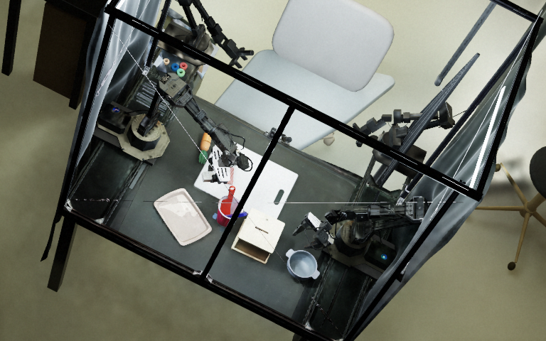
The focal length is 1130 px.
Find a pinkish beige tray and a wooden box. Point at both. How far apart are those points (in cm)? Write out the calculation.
Pinkish beige tray: at (183, 217), depth: about 447.9 cm
Wooden box: at (255, 244), depth: about 438.6 cm
Offset across the image: about 30.4 cm
Depth offset = 447.9 - 438.6 = 9.3 cm
Straight-line distance = sqrt(offset across the image^2 + depth offset^2) = sqrt(30.4^2 + 9.3^2) = 31.8 cm
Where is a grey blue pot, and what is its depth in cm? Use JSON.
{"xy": [303, 268], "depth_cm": 451.4}
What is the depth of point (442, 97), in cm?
428.0
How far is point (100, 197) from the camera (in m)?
4.432
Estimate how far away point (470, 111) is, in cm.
418.6
